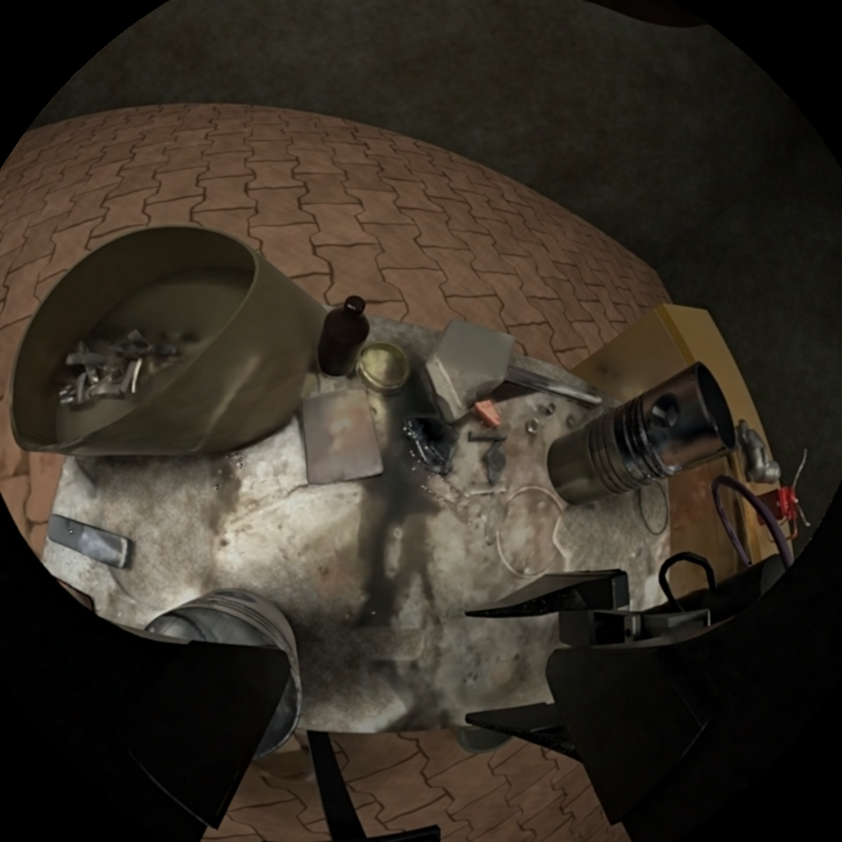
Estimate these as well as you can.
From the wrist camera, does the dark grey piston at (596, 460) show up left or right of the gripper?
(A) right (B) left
A
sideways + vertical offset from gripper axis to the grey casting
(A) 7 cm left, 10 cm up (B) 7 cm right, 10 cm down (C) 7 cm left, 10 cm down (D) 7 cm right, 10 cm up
D
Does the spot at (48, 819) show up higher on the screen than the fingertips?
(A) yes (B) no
B
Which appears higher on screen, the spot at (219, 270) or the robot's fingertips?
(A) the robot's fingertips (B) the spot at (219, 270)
B
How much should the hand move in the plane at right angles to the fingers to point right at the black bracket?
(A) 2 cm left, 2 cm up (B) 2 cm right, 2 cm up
B
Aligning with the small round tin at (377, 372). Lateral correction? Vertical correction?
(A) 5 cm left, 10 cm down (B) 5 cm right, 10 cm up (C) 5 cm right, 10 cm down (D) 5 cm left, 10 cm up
D
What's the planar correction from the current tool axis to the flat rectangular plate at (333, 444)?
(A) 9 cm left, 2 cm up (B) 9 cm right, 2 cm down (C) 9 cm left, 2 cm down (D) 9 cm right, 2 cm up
A
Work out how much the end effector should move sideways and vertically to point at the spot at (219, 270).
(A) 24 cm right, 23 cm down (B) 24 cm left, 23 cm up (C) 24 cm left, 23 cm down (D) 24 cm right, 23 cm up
B
